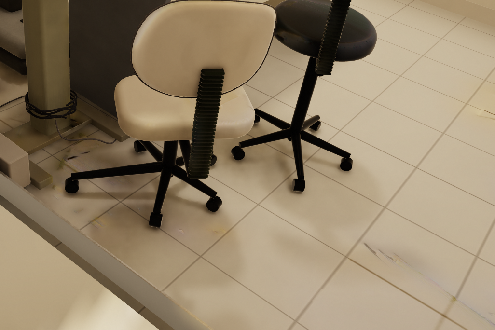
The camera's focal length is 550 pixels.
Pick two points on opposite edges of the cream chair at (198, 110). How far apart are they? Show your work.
True size ≈ 42.8 cm
Edge pixels: (121, 79), (249, 131)
Size in the image = √((249 - 121)² + (131 - 79)²) = 138 px
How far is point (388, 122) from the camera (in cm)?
253.0
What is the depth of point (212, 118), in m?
1.421
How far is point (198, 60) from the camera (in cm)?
131.5
